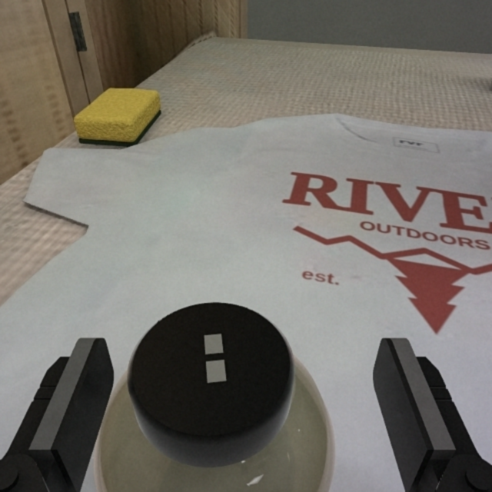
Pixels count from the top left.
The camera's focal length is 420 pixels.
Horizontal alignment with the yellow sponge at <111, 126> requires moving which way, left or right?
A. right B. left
B.
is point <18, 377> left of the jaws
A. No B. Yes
B.
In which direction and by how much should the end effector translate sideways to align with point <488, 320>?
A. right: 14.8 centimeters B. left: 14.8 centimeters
A.
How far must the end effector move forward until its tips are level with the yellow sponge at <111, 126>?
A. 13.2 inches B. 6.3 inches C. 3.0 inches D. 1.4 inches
A.
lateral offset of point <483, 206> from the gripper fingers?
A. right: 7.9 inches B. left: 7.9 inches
A.
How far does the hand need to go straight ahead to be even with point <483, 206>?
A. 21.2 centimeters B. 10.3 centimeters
A.
